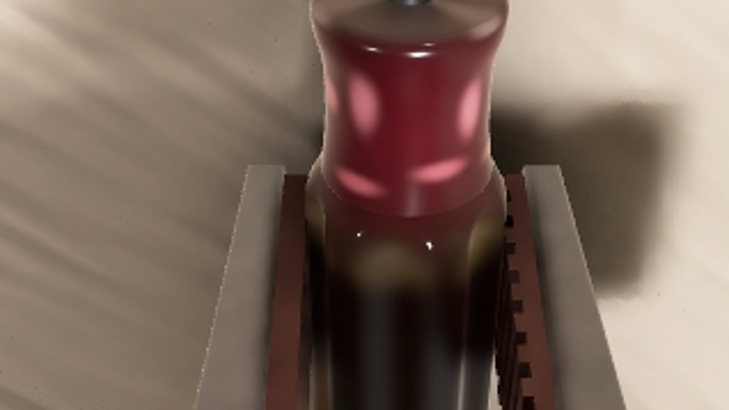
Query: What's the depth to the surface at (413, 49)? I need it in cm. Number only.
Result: 10.7
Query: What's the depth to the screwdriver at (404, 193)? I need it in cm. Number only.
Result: 11.8
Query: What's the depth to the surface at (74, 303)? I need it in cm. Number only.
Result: 16.5
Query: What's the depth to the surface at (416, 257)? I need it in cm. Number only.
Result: 12.1
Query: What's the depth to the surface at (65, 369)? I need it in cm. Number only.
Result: 17.5
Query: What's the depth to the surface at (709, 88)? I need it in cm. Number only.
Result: 14.0
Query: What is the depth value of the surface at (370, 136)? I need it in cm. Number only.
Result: 11.6
